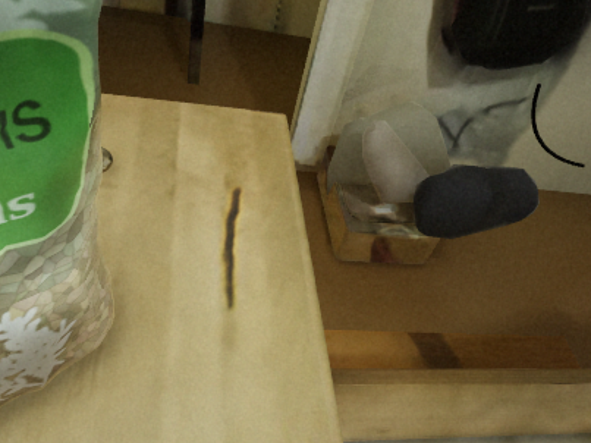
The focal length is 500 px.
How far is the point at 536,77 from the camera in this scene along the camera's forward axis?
5.450ft

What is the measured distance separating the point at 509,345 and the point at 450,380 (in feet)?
4.014

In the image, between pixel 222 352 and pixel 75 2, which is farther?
pixel 222 352

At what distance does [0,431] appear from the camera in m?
0.165

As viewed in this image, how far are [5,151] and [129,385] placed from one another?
11.5cm

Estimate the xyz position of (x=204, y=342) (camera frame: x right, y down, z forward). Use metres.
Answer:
(-0.039, 0.052, 0.207)

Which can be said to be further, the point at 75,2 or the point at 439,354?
the point at 439,354

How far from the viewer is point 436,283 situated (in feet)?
5.016

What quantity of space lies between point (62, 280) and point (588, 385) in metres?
0.365

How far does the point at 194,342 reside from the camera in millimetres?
206

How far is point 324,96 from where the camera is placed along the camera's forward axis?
158.1 centimetres

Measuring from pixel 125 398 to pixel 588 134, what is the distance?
204.3 cm

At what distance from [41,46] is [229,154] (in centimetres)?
20.5

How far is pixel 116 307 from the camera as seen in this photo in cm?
21.0

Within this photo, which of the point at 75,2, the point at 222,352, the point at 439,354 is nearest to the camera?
the point at 75,2

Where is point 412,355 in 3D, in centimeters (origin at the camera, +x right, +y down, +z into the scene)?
(31.1, 36.2, 131.8)

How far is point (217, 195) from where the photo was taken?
273 millimetres

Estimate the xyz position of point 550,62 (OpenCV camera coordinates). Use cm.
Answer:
(79.2, -48.6, 163.0)

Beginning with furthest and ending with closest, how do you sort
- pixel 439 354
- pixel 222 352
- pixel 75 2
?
pixel 439 354, pixel 222 352, pixel 75 2

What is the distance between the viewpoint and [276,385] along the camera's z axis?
0.200 meters

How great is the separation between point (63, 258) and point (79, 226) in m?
0.010

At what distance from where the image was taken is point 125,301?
0.213 metres
